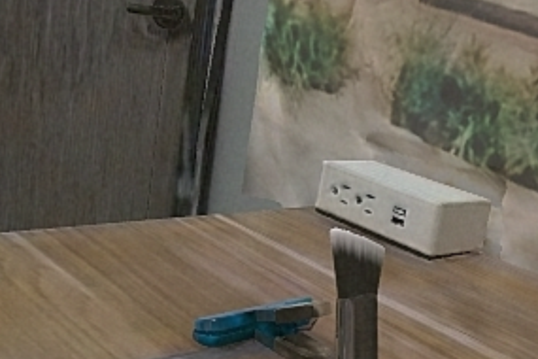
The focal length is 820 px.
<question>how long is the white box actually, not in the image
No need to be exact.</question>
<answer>~6 in</answer>
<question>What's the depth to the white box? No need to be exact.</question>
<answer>~26 in</answer>
